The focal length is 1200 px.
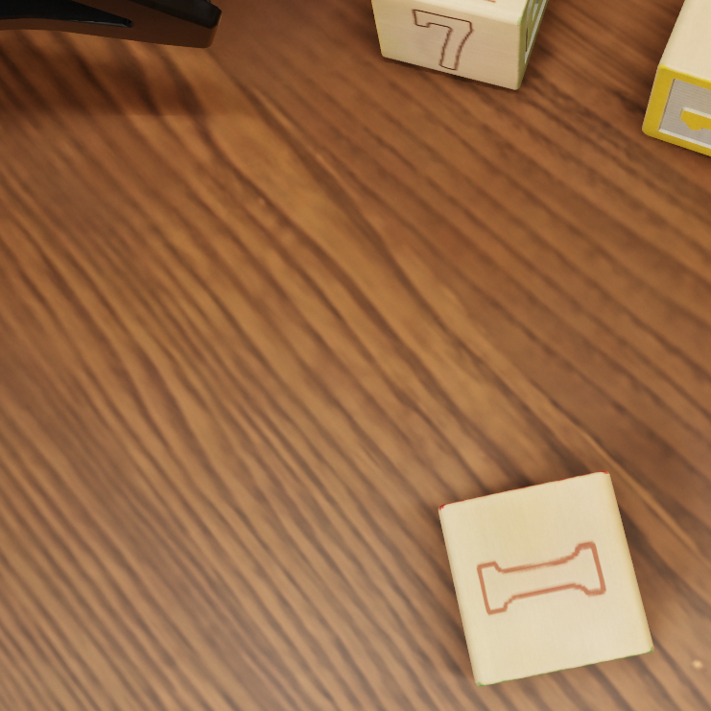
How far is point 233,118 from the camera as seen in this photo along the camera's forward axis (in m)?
0.257

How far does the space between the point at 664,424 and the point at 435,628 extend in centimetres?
5.9

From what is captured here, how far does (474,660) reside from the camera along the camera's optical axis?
0.195m

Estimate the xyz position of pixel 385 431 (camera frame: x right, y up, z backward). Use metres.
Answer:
(0.006, -0.015, -0.237)

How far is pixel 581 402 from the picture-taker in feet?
0.766

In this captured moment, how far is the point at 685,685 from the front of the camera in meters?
0.219

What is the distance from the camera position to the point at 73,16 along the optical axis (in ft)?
0.706

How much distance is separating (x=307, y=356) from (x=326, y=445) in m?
0.019

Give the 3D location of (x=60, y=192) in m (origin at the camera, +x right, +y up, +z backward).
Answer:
(-0.064, 0.035, -0.258)

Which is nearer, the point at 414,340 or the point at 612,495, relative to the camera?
the point at 612,495

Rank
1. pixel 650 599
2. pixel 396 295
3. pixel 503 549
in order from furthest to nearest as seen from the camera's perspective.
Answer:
pixel 396 295 → pixel 650 599 → pixel 503 549

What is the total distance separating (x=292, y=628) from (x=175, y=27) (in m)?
0.114

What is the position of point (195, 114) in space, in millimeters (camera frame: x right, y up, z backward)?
(-35, 52, -259)

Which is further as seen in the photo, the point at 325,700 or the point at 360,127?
the point at 360,127

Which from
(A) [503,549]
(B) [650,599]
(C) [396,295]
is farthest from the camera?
(C) [396,295]

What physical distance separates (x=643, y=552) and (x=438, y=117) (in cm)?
9.8

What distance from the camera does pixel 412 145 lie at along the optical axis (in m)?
0.251

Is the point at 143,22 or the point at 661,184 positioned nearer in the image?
the point at 143,22

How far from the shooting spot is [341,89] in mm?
256

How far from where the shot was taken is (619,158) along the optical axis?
245 millimetres

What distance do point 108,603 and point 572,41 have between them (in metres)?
0.149

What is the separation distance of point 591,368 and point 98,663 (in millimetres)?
112

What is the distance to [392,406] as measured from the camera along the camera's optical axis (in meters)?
0.238
